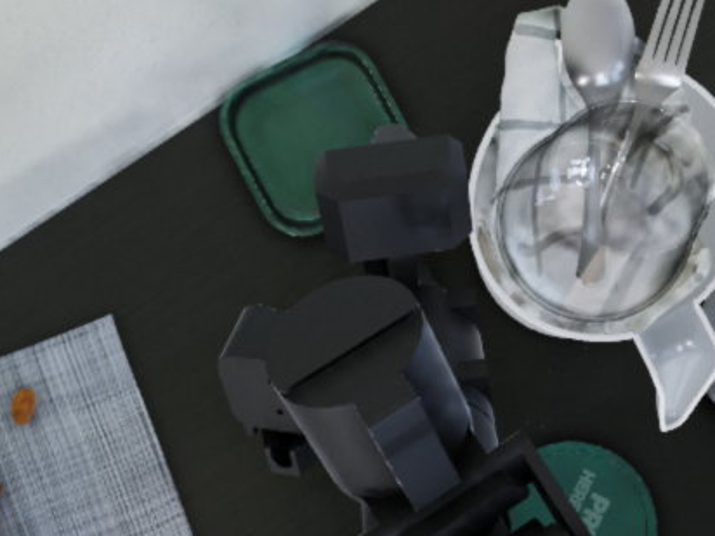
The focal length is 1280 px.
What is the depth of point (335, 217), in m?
0.516
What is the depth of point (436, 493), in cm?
44.5
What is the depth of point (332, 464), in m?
0.448
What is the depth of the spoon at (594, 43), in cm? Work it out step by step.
True size ≈ 3.4 cm
Endpoints: (560, 43), (634, 43)
Size in the image = 634 - 560 = 74 px
Distance = focal length · true size / size in the image = 1280 · 3.4 / 74 = 58.8 cm
